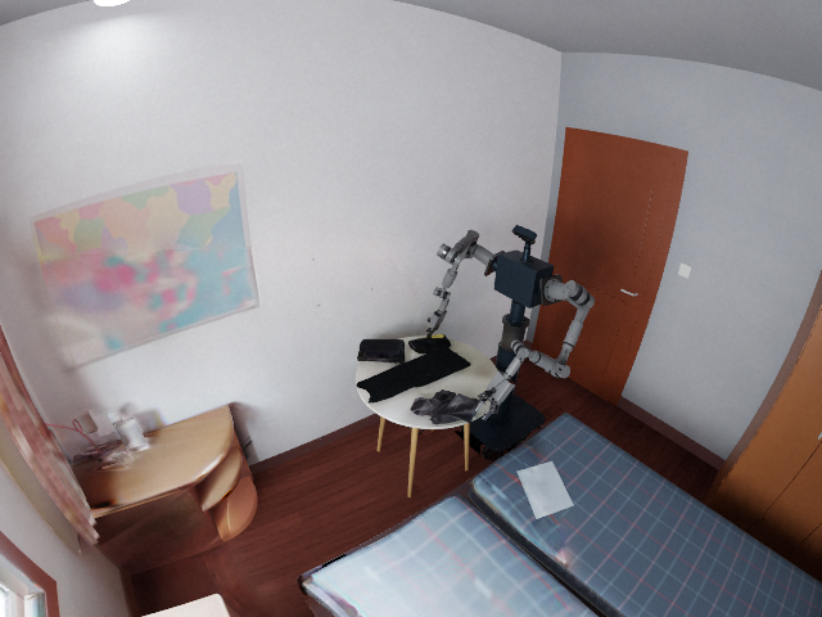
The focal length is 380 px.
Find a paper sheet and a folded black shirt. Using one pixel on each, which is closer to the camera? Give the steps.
Paper sheet: pixel (542, 478), depth ~ 167.5 cm
Folded black shirt: pixel (383, 354), depth ~ 215.9 cm
Comparison: 167.5 < 215.9
Closer: paper sheet
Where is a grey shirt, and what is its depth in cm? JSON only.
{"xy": [450, 402], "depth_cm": 182.6}
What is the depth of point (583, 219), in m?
2.74
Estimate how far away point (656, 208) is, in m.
2.22
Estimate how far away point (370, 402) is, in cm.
187.9
